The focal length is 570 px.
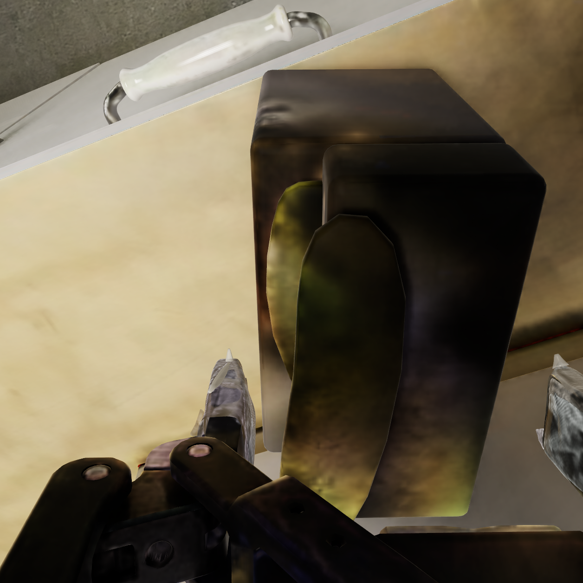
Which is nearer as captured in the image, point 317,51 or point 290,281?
point 290,281

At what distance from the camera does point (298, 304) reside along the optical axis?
0.457 ft

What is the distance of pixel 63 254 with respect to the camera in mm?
284

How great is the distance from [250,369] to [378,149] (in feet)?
0.650

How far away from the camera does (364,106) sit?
0.606ft

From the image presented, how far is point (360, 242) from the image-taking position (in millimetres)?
130

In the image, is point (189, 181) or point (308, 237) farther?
point (189, 181)

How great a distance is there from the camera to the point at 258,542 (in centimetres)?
8.7

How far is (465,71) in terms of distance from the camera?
0.782 feet

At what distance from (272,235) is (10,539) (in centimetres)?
36.3

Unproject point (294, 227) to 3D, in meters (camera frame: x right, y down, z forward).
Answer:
(0.001, -0.018, 0.161)

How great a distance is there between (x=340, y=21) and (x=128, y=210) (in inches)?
9.98

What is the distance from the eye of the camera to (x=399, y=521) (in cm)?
23.1

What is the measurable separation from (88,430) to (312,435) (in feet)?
0.762

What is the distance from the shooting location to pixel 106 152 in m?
0.256

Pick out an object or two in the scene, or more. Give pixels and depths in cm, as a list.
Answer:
- white drawer handle (229, 41): 30.6 cm

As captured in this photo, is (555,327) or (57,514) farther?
(555,327)

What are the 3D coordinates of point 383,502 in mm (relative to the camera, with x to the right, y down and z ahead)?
(31, 70, 191)
